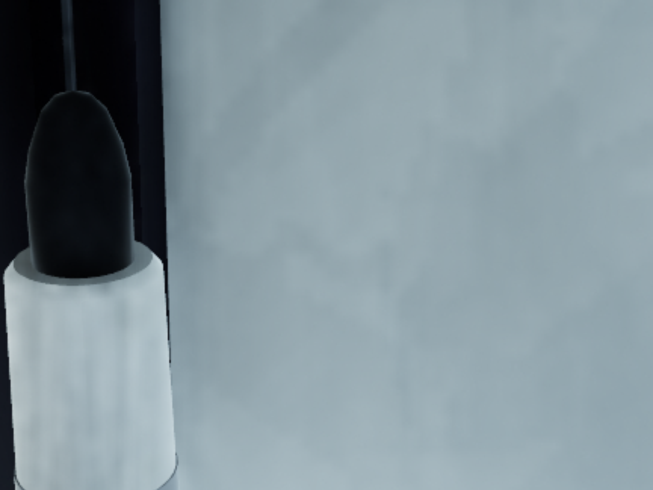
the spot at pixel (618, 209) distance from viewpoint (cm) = 8.9
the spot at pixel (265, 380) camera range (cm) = 11.5
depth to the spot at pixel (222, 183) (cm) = 11.3
